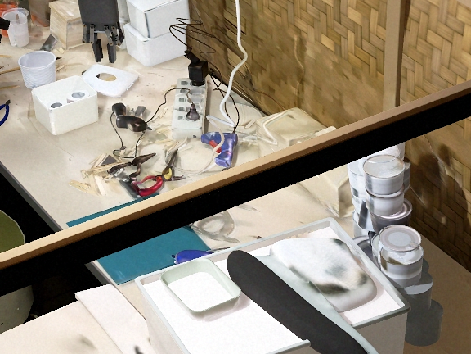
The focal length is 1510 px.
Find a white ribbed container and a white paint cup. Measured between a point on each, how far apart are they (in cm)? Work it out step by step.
White ribbed container: at (34, 63), depth: about 386.2 cm
White paint cup: at (21, 34), depth: about 399.8 cm
Offset across the image: about 10.7 cm
Depth offset = 399.8 - 386.2 = 13.6 cm
Total distance = sqrt(offset across the image^2 + depth offset^2) = sqrt(10.7^2 + 13.6^2) = 17.3 cm
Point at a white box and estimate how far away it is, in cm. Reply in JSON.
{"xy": [159, 54], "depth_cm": 389.8}
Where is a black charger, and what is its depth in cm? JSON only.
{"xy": [195, 75], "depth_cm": 372.9}
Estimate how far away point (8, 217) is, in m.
4.034
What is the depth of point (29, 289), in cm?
393.7
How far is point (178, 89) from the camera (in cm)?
373.9
